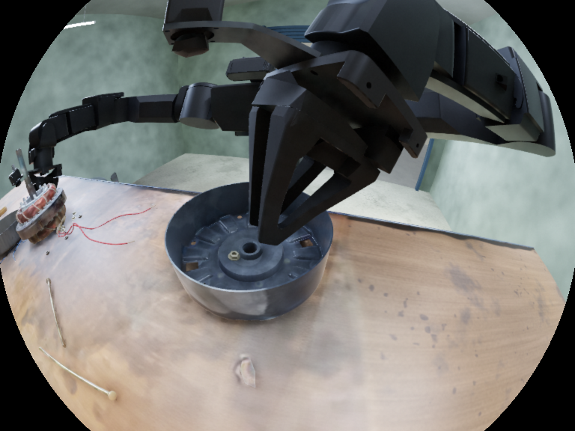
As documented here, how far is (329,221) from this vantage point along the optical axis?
0.548 feet

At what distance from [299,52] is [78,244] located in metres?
0.350

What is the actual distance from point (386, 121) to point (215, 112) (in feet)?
1.471

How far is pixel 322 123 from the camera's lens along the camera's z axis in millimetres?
76

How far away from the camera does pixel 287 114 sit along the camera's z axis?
0.072 meters

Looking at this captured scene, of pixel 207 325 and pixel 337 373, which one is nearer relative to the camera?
pixel 337 373

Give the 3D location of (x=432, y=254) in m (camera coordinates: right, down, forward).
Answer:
(0.186, 0.050, 0.209)

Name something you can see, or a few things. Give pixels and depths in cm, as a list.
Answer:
- stator ring (60, 218): 19.4 cm

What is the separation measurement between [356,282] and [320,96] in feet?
0.529

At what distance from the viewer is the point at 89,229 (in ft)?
0.681

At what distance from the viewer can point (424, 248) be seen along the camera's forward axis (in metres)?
0.217

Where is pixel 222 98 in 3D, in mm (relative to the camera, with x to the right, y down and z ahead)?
(-150, -271, 394)

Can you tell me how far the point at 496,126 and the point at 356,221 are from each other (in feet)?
0.774

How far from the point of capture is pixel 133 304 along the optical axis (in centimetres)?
13.6

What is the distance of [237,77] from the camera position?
1.022ft

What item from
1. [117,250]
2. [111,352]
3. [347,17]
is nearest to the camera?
[347,17]

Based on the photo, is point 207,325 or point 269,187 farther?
point 207,325

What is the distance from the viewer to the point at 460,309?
139 millimetres
